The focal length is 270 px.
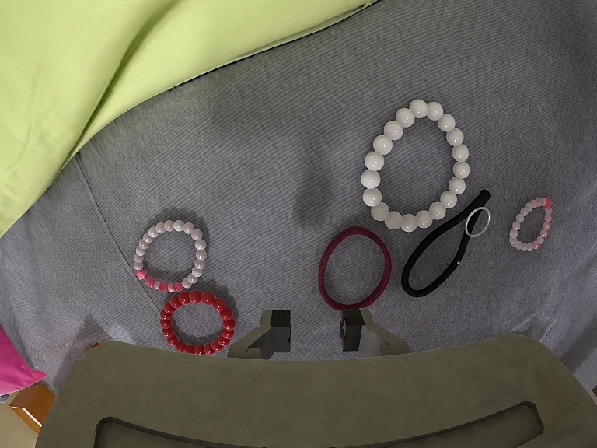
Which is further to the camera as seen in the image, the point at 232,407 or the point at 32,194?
the point at 32,194

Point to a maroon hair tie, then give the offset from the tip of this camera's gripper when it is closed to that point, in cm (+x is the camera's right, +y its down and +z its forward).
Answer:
[351, 229], offset (2.2, -4.9, 1.5)

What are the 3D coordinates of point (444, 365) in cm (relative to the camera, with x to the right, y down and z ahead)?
(5.4, 5.2, 8.2)

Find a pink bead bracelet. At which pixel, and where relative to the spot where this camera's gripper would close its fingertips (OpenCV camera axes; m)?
(546,202), offset (0.183, -0.068, 0.005)

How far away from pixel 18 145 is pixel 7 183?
30 mm

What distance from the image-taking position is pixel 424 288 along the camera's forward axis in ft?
0.575

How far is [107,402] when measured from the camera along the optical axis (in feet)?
0.201

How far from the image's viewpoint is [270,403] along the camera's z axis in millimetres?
72

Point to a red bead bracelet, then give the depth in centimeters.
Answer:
(228, 315), 17.9 centimeters

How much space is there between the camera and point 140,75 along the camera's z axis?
0.397 feet

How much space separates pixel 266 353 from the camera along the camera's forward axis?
122 mm

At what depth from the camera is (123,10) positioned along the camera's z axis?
93 mm

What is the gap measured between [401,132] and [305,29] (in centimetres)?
7.8

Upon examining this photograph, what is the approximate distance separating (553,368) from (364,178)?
0.133m

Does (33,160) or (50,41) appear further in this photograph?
(33,160)

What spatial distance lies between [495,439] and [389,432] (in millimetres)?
36

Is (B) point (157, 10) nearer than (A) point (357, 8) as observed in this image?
Yes

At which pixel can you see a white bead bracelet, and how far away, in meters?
(457, 188), 0.146 meters

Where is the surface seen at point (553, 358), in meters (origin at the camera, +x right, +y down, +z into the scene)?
(0.104, 0.054, 0.067)

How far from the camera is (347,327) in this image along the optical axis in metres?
0.125

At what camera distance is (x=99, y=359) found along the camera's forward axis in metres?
0.079
